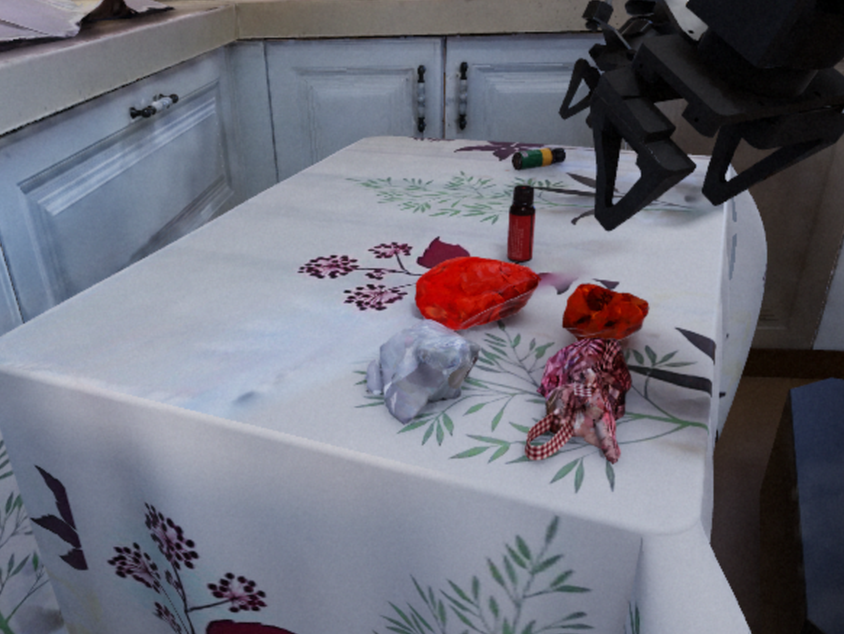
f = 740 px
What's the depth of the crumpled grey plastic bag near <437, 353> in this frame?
48.2 cm.

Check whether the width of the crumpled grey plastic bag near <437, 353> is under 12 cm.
Yes.

